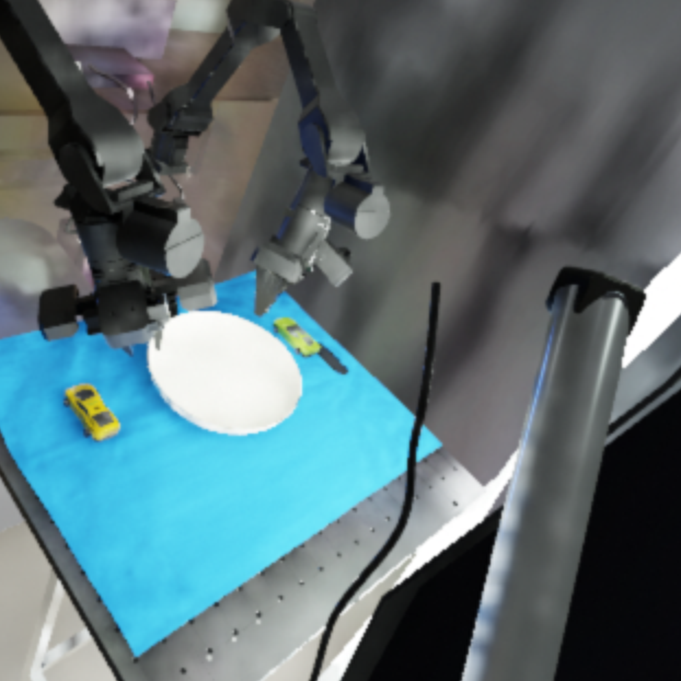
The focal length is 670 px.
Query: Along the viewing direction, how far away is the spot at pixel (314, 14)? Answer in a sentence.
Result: The spot at pixel (314, 14) sits 860 mm from the camera.
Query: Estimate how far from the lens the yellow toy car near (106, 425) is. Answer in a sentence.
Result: From the lens, the yellow toy car near (106, 425) is about 700 mm away.
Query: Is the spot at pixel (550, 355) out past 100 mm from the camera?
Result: Yes
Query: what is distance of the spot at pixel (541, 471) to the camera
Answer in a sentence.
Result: From the viewpoint of this photo, the spot at pixel (541, 471) is 262 mm away.
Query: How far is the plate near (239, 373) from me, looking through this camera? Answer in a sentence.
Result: From the lens, the plate near (239, 373) is about 861 mm away.
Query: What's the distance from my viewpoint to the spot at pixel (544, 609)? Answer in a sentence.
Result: The spot at pixel (544, 609) appears at a camera distance of 249 mm.
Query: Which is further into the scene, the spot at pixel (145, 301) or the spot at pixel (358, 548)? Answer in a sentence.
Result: When the spot at pixel (145, 301) and the spot at pixel (358, 548) are compared by camera distance, the farther is the spot at pixel (358, 548).
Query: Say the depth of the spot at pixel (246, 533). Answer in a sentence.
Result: The z-distance from the camera to the spot at pixel (246, 533) is 701 mm.
